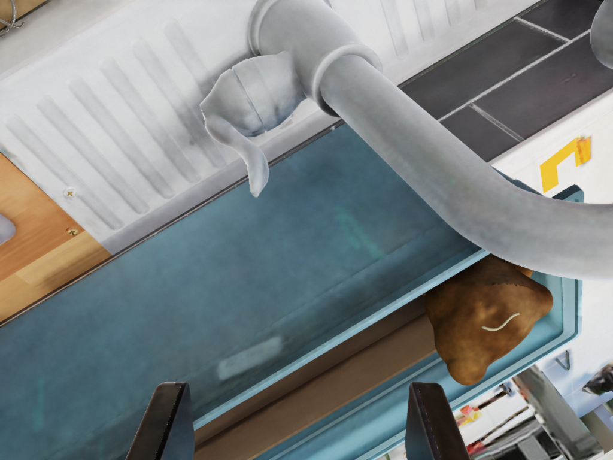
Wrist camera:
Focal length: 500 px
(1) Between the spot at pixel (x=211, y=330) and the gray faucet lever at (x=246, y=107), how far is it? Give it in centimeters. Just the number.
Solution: 9.7
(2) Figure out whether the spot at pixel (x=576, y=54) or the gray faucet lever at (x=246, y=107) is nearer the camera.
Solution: gray faucet lever at (x=246, y=107)
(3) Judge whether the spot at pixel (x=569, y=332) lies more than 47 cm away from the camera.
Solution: No
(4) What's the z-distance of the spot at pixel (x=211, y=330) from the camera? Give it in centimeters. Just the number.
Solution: 19.4
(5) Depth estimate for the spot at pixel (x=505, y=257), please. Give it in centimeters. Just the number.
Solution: 13.4
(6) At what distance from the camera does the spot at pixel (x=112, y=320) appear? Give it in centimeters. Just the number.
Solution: 22.4
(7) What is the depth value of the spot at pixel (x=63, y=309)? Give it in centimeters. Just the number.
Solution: 24.6
